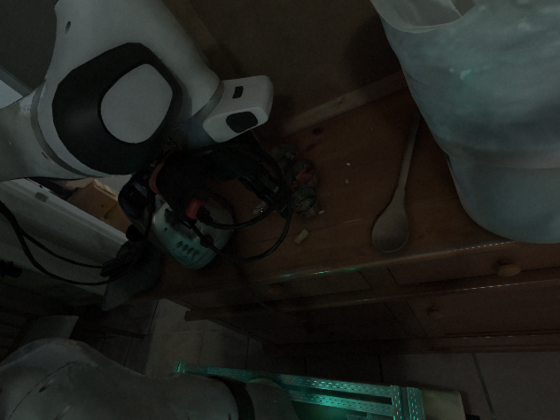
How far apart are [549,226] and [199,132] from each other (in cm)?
39.8

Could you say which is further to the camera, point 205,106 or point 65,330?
point 65,330

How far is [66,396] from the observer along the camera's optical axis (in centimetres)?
22.4

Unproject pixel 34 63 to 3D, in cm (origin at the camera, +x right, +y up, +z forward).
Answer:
(-65.9, 39.2, 70.9)

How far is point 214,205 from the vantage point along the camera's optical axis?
24.20 inches

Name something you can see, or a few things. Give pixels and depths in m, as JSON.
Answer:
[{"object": "wooden spoon", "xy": [392, 237], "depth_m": 0.462}]

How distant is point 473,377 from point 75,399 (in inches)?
47.23

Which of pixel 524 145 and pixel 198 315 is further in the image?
pixel 198 315

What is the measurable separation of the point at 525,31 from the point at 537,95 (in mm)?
47

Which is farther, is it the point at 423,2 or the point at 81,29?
the point at 423,2

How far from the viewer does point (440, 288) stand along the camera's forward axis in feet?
2.14

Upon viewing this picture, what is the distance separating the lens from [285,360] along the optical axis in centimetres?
134.2

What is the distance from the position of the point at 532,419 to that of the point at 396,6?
1213 mm

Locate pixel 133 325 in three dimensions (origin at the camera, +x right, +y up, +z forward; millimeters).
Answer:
(-1022, -795, 1953)

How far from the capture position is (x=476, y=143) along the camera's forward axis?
0.891 feet

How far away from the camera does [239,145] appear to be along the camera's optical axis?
30.1 centimetres

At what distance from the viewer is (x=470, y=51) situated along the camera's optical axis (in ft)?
0.68

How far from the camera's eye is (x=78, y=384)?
235mm
